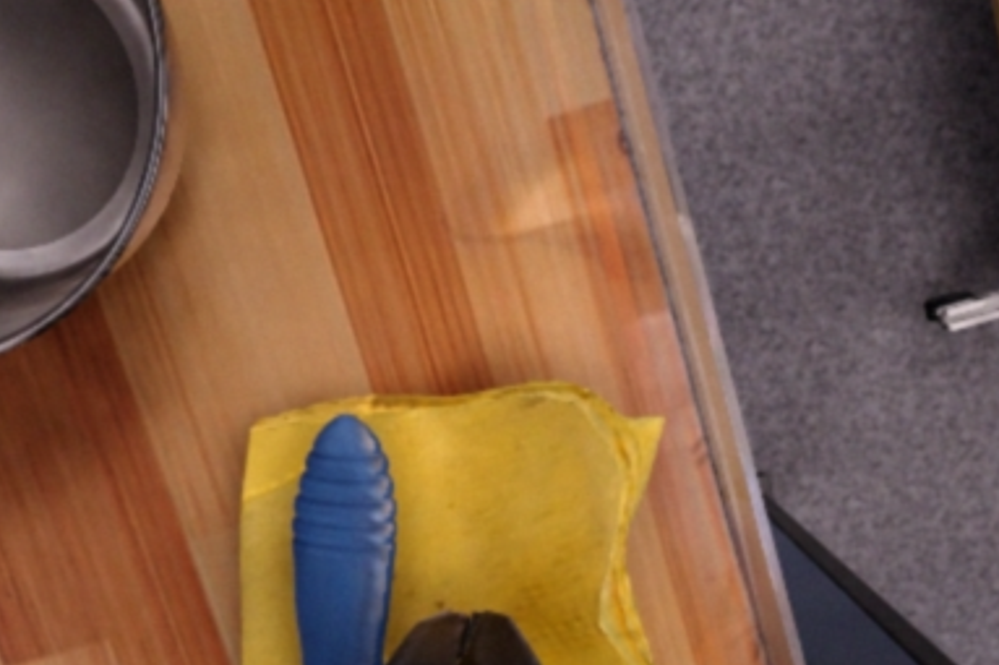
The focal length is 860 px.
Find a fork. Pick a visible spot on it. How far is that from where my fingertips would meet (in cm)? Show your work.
Where the fingertips would meet: pixel (469, 652), depth ~ 20.9 cm
Fork: pixel (356, 465), depth ~ 20.2 cm
Ahead = object depth - fingertip depth = 20.2 - 20.9 = -0.7 cm
Right of the fingertips ~ -2.7 cm
Down from the fingertips ~ -4.6 cm
Straight-line distance = sqrt(ahead**2 + right**2 + down**2) = sqrt((-0.7)**2 + (-2.7)**2 + (-4.6)**2) = 5.4 cm
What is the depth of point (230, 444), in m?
0.226
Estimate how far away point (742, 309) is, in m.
0.818
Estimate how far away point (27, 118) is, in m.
0.212
